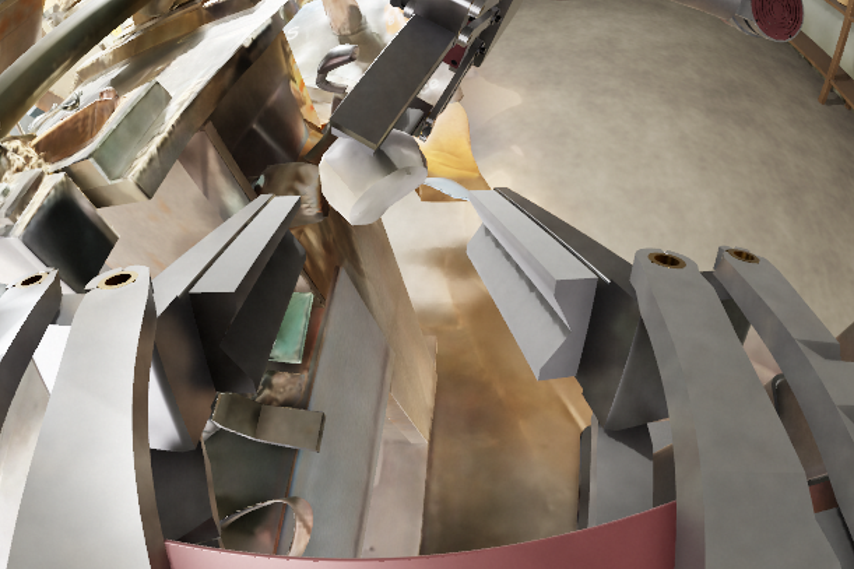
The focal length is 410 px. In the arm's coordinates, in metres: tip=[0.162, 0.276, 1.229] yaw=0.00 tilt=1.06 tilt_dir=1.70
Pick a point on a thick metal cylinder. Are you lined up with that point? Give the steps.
Thick metal cylinder: at (21, 77)
Spot straight below the gripper: (481, 495)
Error right in the image ≈ -0.288 m
Error up in the image ≈ 0.185 m
Image right, in the arm's axes = (cos(yaw), sin(yaw)) = (cos(0.00), sin(0.00)) = (1.000, 0.000)
Image up, in the arm's axes = (-sin(yaw), cos(yaw)) = (0.000, 1.000)
Move = error right × image right + error up × image up = -0.288 × (1.000, 0.000) + 0.185 × (0.000, 1.000) = (-0.288, 0.185) m
New position = tip + move = (0.162, 0.276) + (-0.288, 0.185) = (-0.126, 0.461) m
Length of the move = √((-0.288)² + 0.185²) = 0.342 m
Lined up (within 0.02 m)? 0.342 ≥ 0.02, so no
